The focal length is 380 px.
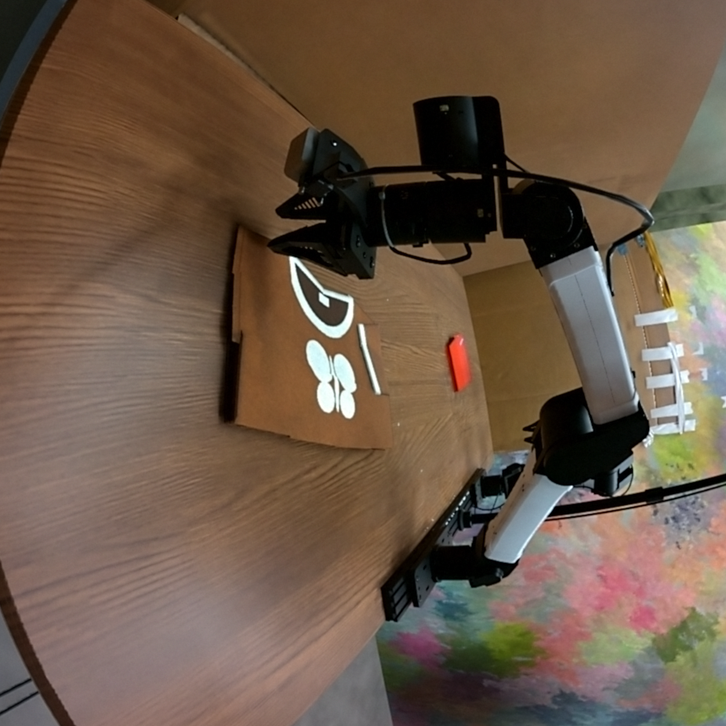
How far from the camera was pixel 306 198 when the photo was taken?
340mm

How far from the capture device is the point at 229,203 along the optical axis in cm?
35.2

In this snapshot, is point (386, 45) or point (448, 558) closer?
point (386, 45)

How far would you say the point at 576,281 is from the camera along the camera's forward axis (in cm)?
27.6

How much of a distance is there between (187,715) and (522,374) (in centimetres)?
156.2

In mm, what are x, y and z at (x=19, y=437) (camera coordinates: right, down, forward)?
(-193, 40, 149)

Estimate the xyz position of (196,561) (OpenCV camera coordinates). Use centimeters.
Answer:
(-12.5, 14.9, 23.9)

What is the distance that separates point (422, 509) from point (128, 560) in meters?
0.565

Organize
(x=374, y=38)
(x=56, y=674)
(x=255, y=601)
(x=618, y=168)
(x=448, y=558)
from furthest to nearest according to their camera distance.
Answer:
(x=618, y=168)
(x=448, y=558)
(x=374, y=38)
(x=255, y=601)
(x=56, y=674)

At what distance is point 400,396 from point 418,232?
1.315 feet

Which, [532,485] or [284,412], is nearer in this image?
[284,412]

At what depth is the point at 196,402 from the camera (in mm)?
278

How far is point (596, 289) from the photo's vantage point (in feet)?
0.907

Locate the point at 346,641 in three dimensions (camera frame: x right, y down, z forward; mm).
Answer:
(-19, 339, 374)

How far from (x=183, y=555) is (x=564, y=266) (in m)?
0.369

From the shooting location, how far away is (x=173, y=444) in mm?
250

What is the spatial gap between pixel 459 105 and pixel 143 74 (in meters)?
0.299

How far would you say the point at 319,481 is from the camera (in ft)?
1.326

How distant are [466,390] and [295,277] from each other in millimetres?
904

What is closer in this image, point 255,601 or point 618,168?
point 255,601

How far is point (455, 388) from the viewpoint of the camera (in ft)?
3.460

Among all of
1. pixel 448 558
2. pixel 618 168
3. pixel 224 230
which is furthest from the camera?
pixel 618 168

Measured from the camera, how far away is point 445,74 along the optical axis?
1.551ft
